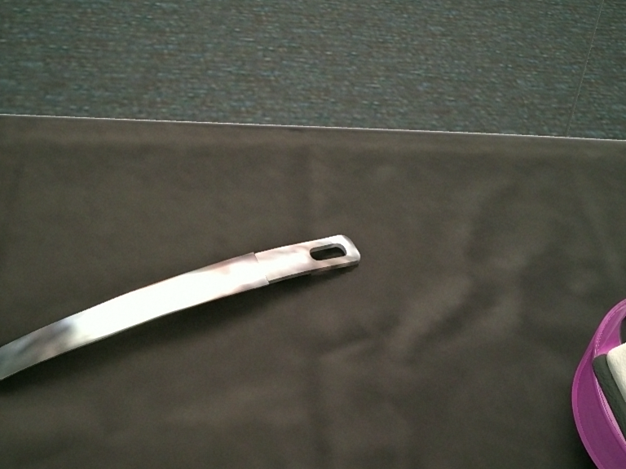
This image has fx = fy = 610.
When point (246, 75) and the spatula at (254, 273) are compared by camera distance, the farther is point (246, 75).
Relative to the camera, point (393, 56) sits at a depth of 4.4 ft.
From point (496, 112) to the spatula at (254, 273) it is 3.6 ft.
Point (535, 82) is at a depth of 4.5 ft.
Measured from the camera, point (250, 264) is 1.1 ft away.
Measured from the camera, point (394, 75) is 4.2 ft away.
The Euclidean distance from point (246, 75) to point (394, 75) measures 1.0 ft.
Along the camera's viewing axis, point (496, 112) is 4.2 ft out.
